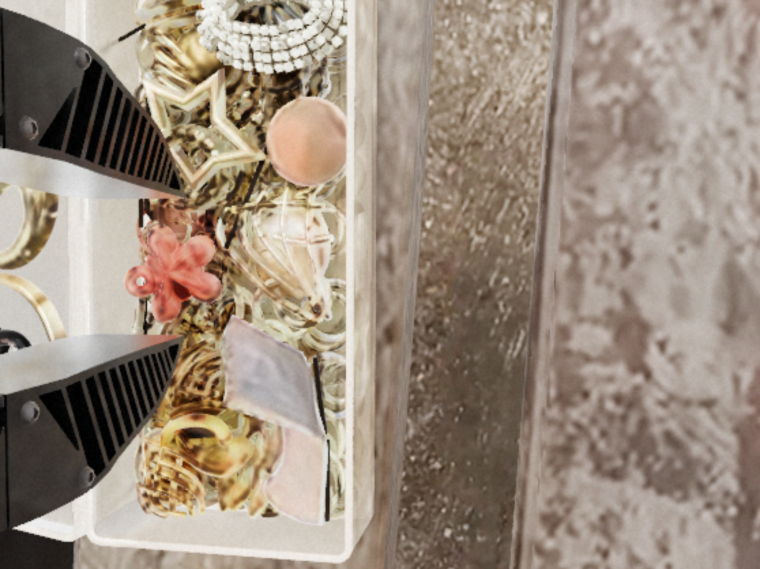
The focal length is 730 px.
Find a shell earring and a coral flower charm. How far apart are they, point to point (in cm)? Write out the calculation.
Shell earring: at (290, 211), depth ≈ 19.4 cm
Coral flower charm: at (184, 278), depth ≈ 18.8 cm
Difference across the image ≈ 3.2 cm
Depth difference = 19.4 − 18.8 = 0.6 cm
Straight-line distance = √(difference across the image² + depth difference²) = √(3.2² + 0.6²) = 3.3 cm
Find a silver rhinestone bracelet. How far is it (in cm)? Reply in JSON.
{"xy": [323, 2], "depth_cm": 17.9}
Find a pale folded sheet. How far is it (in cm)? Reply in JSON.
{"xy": [266, 394], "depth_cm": 18.7}
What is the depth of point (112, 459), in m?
0.15
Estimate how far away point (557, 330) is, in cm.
19.6
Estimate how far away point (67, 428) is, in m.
0.13
